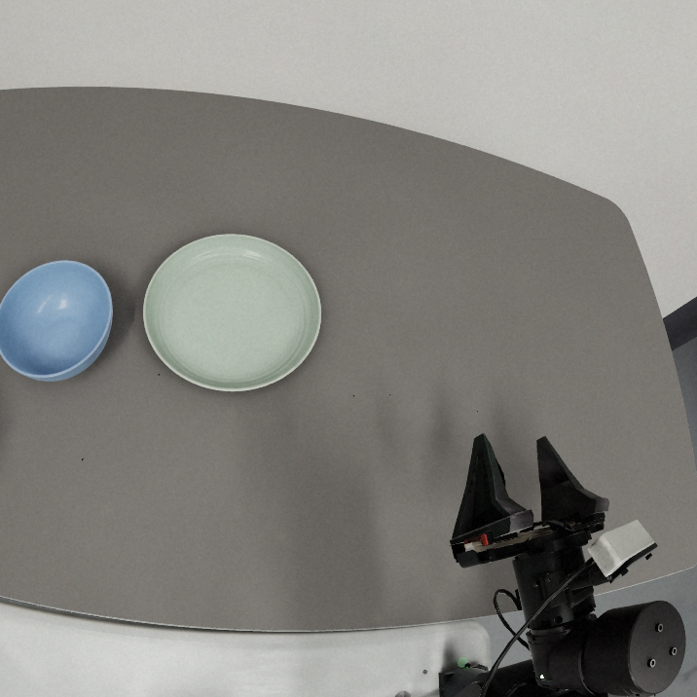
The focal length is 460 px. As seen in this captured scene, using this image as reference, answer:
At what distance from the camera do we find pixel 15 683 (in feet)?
0.91

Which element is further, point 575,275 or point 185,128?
point 575,275

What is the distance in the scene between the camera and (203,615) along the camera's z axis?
1.218 ft

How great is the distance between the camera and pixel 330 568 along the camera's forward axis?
42.4 cm

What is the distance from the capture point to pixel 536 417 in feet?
1.86

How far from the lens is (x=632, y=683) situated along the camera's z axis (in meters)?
0.18

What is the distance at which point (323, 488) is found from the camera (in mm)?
458

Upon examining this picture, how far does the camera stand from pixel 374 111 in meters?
0.72

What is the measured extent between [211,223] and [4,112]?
1.568 feet

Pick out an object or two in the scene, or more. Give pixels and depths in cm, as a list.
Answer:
- green plate (238, 287): 52.5 cm
- blue bowl (43, 332): 43.6 cm

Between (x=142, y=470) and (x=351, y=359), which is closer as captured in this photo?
(x=142, y=470)

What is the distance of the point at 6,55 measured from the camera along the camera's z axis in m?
0.52

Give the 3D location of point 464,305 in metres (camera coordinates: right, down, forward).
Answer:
(0.159, -0.060, 0.612)

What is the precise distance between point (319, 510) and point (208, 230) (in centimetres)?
36.6

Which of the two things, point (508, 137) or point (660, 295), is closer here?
point (508, 137)

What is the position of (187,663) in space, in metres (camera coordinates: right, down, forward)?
(-0.156, 0.295, 0.342)

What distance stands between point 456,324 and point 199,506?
1.271 ft

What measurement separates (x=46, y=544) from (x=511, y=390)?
0.57 m
